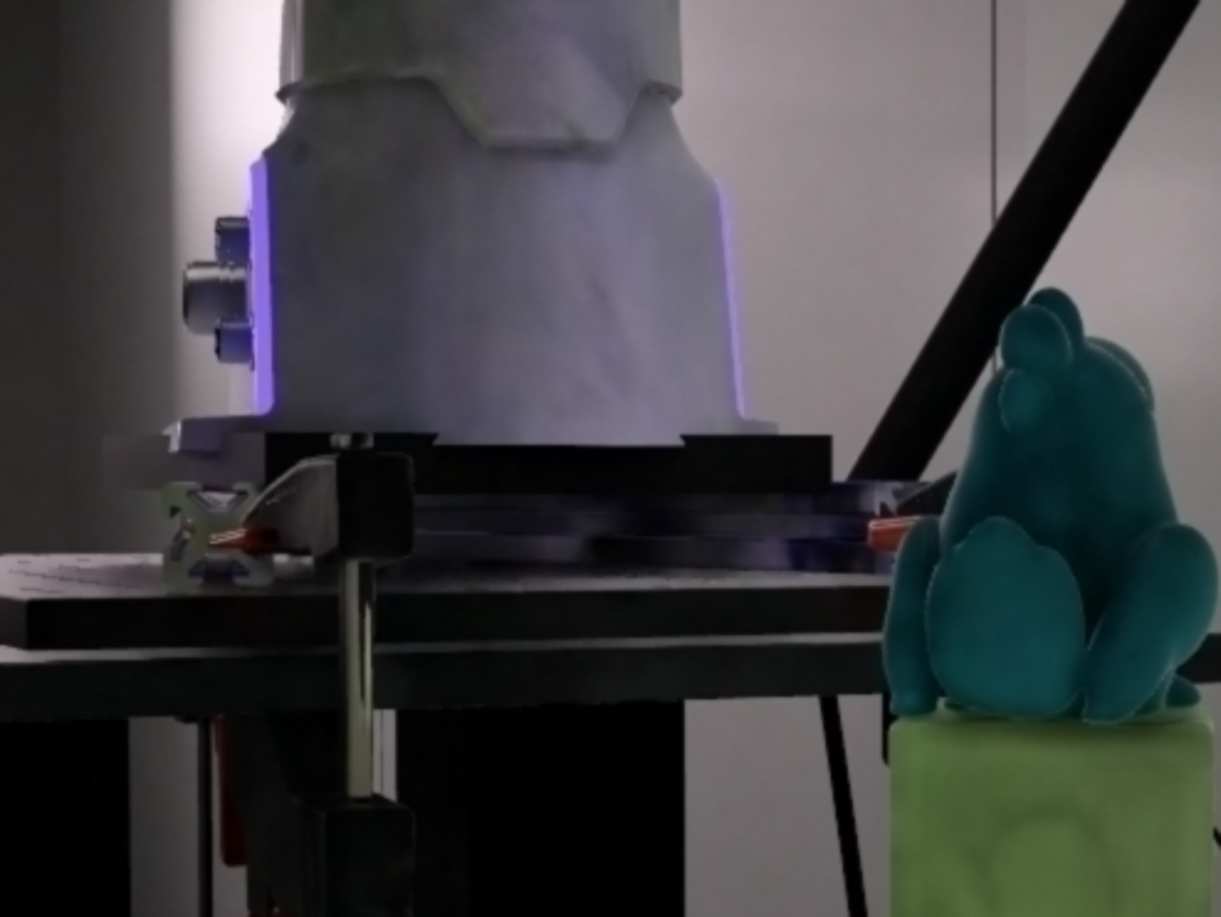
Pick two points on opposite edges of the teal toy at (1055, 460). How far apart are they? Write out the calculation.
True span ≈ 7.3 cm
Edges: (1046, 718), (1062, 292)
Span in the image = sqrt((1062 - 1046)^2 + (718 - 292)^2) = 426 px
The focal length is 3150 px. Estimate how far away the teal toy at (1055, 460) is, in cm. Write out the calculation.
Distance from the camera = focal length * true span / span in the image = 3150 * 7.3 / 426 = 54.0 cm
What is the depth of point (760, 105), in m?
2.410
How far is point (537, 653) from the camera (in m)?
0.743
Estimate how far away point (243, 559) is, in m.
0.834
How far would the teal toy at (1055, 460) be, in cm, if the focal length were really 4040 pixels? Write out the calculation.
Distance from the camera = focal length * true span / span in the image = 4040 * 7.3 / 426 = 69.2 cm
